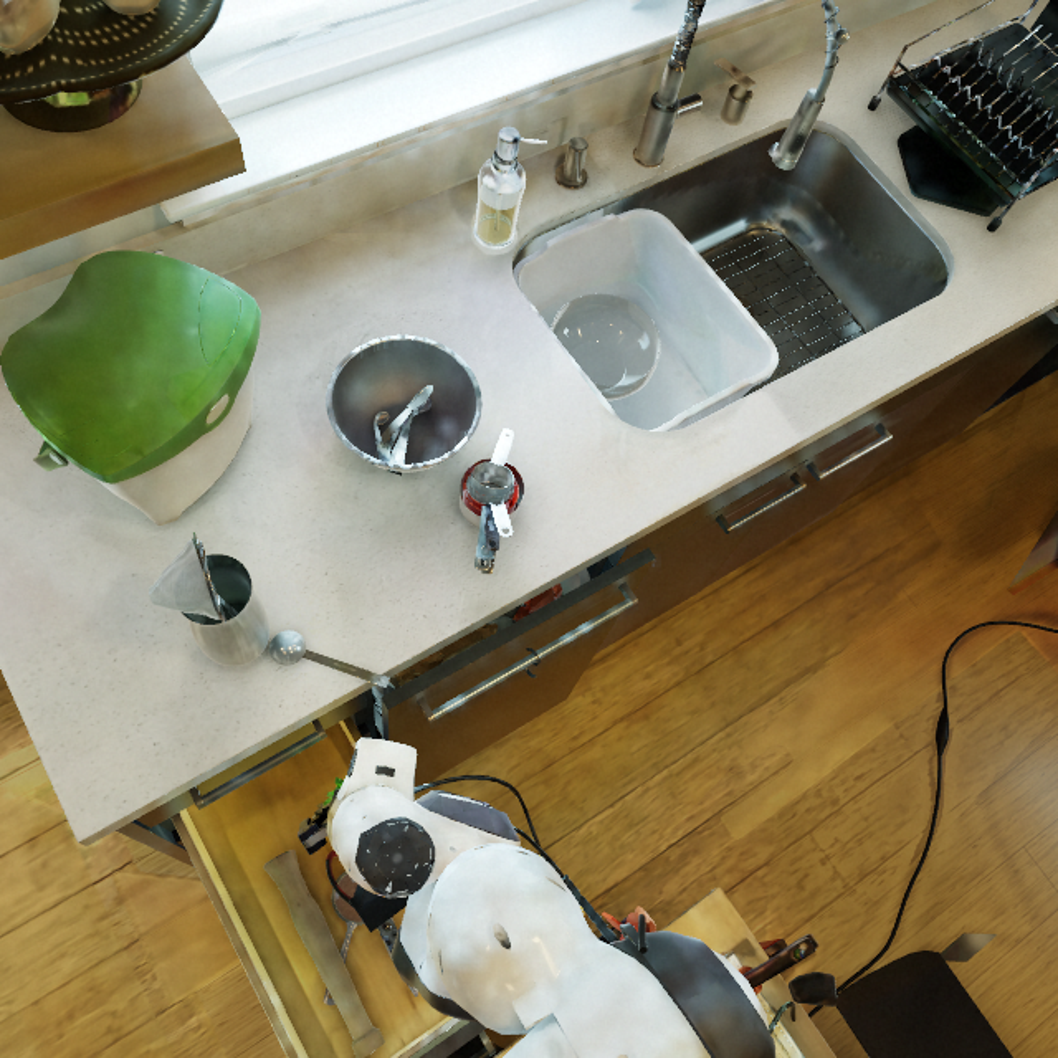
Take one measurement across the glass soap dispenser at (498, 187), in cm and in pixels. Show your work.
Physical span ≈ 6.5 cm
Edge pixels: (478, 180), (522, 195)
Span in the image = √((522 − 478)² + (195 − 180)²) = 46 px
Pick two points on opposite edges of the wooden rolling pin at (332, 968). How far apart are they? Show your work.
Physical span ≈ 27.7 cm
Edge pixels: (277, 856), (373, 1051)
Span in the image = √((373 − 277)² + (1051 − 856)²) = 217 px
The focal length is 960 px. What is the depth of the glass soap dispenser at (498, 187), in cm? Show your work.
Depth = focal length × physical span / span in the image = 960 × 6.5 / 46 = 135.7 cm
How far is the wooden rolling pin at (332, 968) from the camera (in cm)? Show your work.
Depth = focal length × physical span / span in the image = 960 × 27.7 / 217 = 122.5 cm
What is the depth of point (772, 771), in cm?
211.3
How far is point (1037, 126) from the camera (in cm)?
166.5
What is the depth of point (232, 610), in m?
1.070
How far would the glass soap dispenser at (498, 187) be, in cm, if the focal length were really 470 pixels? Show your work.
Depth = focal length × physical span / span in the image = 470 × 6.5 / 46 = 66.4 cm
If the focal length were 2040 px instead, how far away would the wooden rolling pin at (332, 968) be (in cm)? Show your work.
Depth = focal length × physical span / span in the image = 2040 × 27.7 / 217 = 260.4 cm
